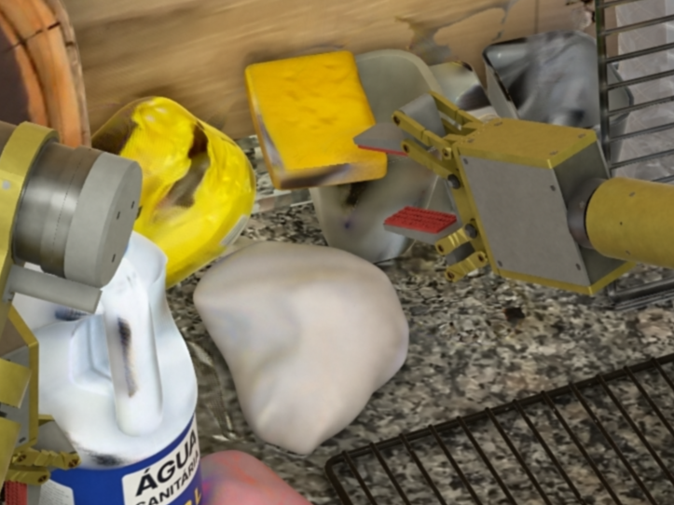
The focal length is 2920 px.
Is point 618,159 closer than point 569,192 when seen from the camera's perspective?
No

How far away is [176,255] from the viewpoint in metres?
1.978

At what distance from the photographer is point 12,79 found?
1847 millimetres

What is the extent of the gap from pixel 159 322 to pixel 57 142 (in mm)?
384

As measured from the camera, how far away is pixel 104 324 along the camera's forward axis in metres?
1.675

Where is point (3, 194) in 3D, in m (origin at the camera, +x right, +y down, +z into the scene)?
(-0.153, -0.027, 1.342)

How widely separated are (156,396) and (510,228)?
244 millimetres

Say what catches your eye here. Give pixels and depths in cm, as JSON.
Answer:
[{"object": "large yellow sponge", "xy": [309, 118], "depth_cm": 194.9}]

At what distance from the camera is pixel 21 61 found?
1844mm

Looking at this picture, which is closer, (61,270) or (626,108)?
(61,270)

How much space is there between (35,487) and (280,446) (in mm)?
319

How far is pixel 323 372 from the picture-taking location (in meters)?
1.907

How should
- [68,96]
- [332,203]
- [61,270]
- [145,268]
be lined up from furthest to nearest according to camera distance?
[332,203]
[68,96]
[145,268]
[61,270]

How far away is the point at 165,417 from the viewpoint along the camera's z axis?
1.737 meters

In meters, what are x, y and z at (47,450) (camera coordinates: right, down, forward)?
(-0.161, 0.110, 1.621)

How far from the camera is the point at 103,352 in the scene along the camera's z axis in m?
1.735

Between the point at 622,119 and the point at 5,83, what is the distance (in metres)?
0.423

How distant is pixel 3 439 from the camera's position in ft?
4.426
